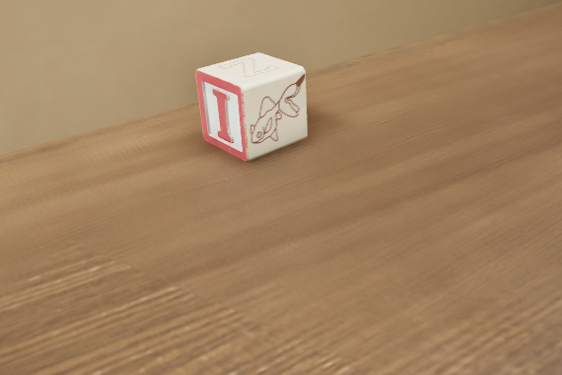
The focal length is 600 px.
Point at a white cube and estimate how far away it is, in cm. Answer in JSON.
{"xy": [237, 98], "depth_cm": 21.3}
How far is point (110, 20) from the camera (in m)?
0.244
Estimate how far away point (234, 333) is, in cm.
14.4
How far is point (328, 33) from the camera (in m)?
0.316
